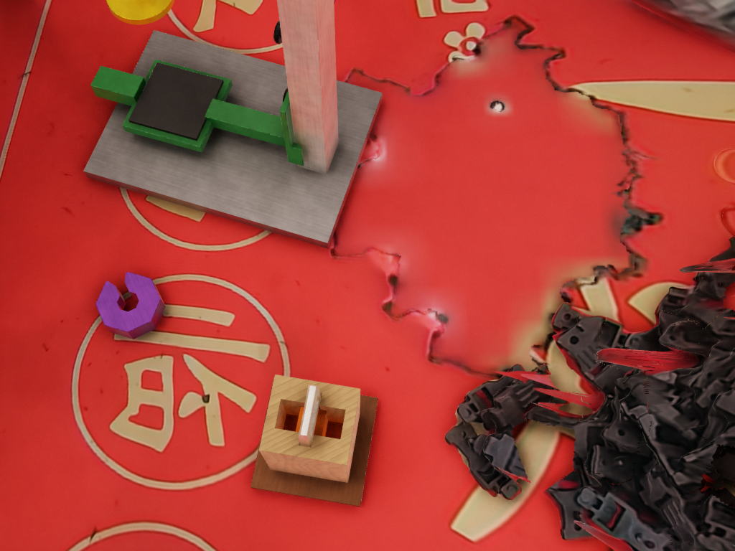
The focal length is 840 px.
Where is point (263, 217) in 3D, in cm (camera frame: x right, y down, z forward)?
(-7.4, -4.1, 59.4)

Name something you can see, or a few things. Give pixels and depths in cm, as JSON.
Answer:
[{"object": "green platform", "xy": [155, 109], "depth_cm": 60.1}, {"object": "wooden block", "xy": [326, 476], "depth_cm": 51.9}]

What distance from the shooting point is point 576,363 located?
0.56 meters

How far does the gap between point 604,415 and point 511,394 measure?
6.2cm

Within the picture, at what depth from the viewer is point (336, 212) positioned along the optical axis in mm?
596

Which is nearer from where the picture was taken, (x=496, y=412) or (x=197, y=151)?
(x=496, y=412)

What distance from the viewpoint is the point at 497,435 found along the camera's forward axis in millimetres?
530

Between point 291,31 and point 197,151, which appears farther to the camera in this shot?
point 197,151

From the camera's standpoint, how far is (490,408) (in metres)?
0.54

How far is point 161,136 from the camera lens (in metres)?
0.60

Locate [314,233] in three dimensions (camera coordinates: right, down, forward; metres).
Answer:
(-0.037, -0.029, 0.590)

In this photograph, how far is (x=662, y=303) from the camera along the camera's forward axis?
1.886ft

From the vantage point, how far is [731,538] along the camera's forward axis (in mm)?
486

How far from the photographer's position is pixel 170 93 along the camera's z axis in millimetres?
606

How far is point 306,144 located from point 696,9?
32.0 cm

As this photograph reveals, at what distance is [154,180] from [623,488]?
1.239ft

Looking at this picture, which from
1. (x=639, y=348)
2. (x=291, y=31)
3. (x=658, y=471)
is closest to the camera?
(x=291, y=31)

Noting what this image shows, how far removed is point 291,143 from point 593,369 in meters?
0.25
